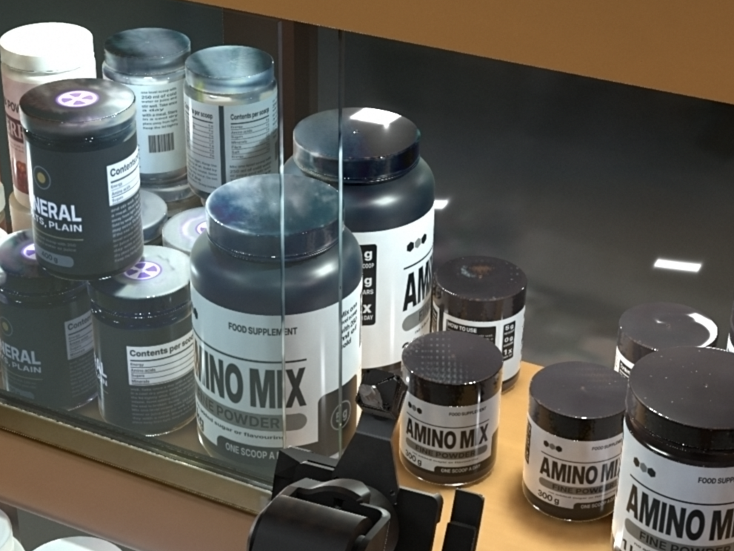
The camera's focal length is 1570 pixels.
Next: the small black tub at (578, 480) or the spot at pixel (405, 385), which is closer to the camera?
the spot at pixel (405, 385)

Next: the spot at pixel (397, 499) or the spot at pixel (533, 526), which is closer to the camera?
the spot at pixel (397, 499)

What depth does the camera see the spot at pixel (509, 341) at?
1.55 m

How far does the camera sit from the spot at pixel (208, 491)?
1.42 m

